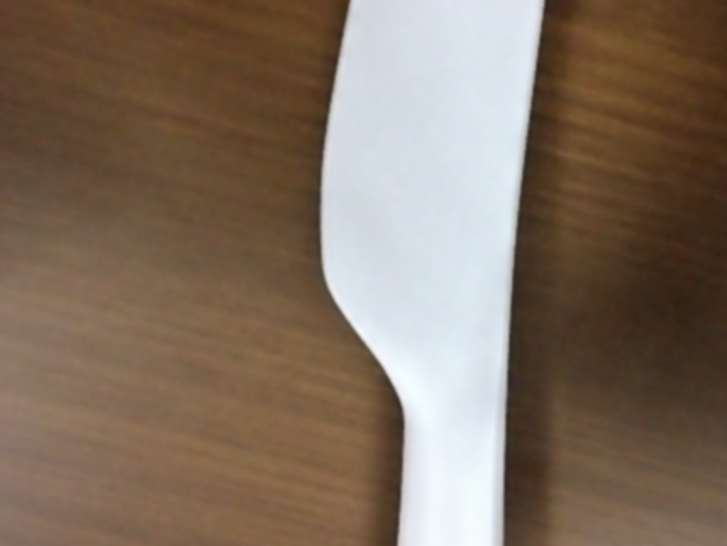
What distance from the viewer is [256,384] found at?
5.03 inches

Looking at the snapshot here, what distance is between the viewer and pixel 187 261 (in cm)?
12.3

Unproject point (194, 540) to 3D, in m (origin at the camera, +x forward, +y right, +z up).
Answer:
(0.138, -0.021, -0.034)

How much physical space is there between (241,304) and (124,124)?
0.96 inches

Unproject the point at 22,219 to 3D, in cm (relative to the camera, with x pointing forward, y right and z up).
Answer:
(12.3, -3.9, 0.6)

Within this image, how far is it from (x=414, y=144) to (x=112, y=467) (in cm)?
5.7

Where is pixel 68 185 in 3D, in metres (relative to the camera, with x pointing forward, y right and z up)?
(0.120, -0.033, 0.010)

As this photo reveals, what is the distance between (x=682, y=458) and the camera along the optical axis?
0.413 ft

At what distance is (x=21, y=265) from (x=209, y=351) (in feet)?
0.08

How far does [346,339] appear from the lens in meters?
0.12

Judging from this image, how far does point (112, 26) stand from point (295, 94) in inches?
0.81

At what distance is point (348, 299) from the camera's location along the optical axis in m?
0.12

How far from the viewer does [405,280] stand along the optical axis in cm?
11.5

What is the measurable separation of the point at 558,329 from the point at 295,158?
36 mm

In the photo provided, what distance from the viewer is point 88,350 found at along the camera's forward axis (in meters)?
0.13

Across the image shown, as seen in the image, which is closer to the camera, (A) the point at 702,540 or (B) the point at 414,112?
(B) the point at 414,112

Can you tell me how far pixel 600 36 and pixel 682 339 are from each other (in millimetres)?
37

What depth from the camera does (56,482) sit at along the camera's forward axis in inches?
5.36

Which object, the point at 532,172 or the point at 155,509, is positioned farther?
the point at 155,509

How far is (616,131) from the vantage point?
11.1 cm
